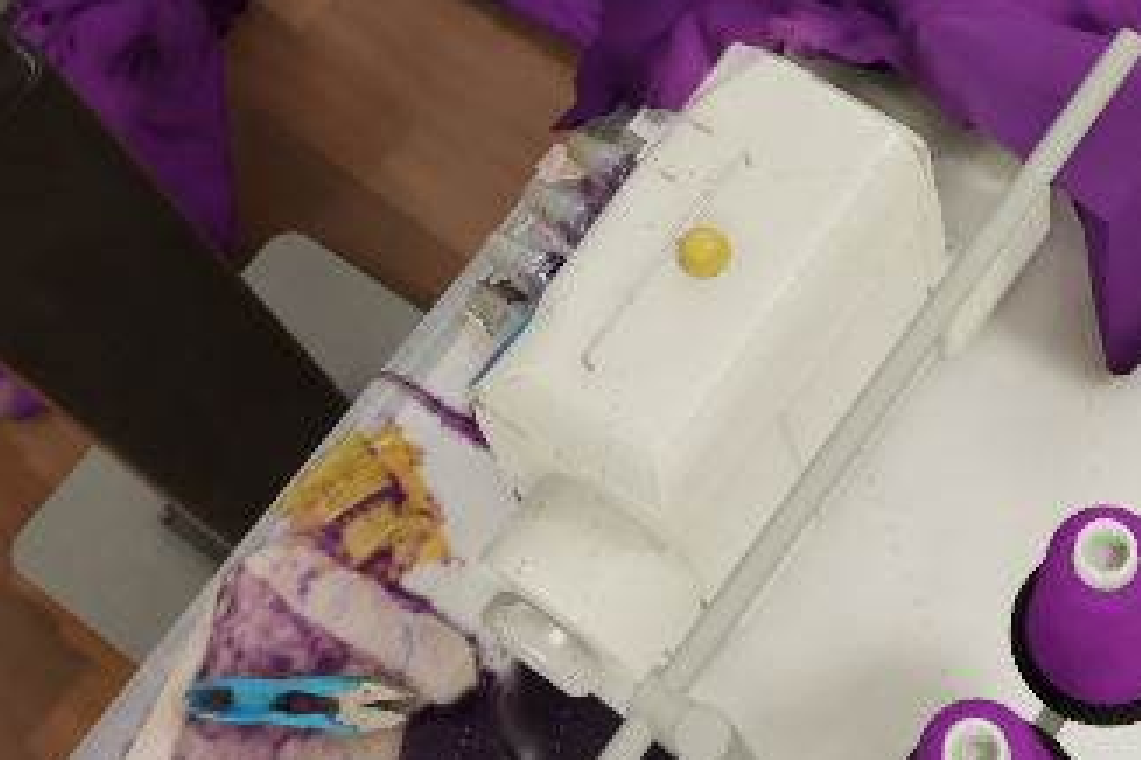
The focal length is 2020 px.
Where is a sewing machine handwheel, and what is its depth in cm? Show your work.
Pixel: (526, 628)
Edge pixels: (490, 603), (595, 682)
Apparent size = √((595 − 490)² + (682 − 603)²) = 131 px
Real size ≈ 6.4 cm
Distance from the camera = focal length × real size / apparent size = 2020 × 6.4 / 131 = 98.7 cm
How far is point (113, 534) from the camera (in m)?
1.931
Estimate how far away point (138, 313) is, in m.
1.449
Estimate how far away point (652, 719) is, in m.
0.460
